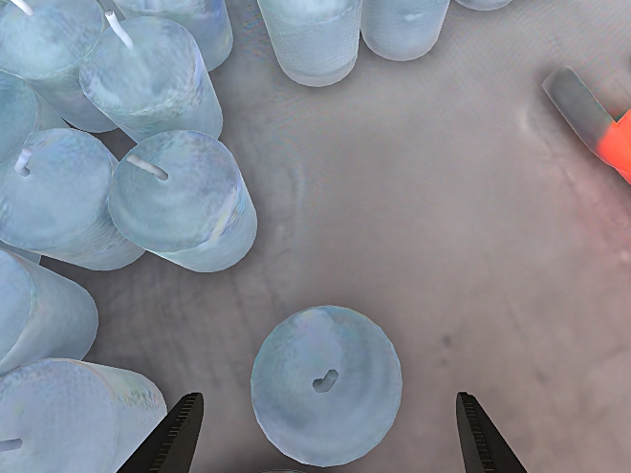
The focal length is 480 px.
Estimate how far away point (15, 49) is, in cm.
15.2
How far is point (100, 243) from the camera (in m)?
0.145
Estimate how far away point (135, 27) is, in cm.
15.6
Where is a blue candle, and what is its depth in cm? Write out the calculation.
Position in the image: (303, 379)
Endpoints: (251, 395), (401, 376)
Size in pixels = sqrt((401 - 251)^2 + (395 - 376)^2) = 151 px
Actual size ≈ 3.8 cm
Depth = focal length * actual size / size in pixels = 480 * 3.8 / 151 = 12.1 cm
